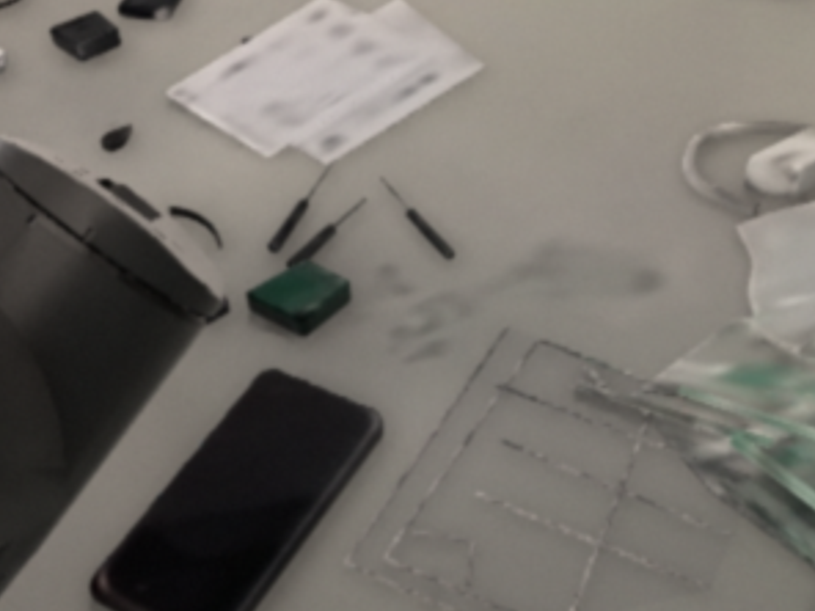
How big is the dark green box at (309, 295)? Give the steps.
Physical size ≈ 4.9 cm
Opposite edges: (267, 319), (341, 278)
Apparent size = sqrt((341 - 267)^2 + (319 - 278)^2) = 85 px
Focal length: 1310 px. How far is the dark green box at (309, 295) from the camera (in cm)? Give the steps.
Depth = focal length * physical size / apparent size = 1310 * 4.9 / 85 = 75.5 cm
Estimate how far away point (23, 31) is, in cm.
97.8
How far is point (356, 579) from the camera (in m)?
0.644
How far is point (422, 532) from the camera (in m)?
0.654
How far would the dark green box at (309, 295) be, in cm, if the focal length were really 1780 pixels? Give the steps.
Depth = focal length * physical size / apparent size = 1780 * 4.9 / 85 = 102.6 cm
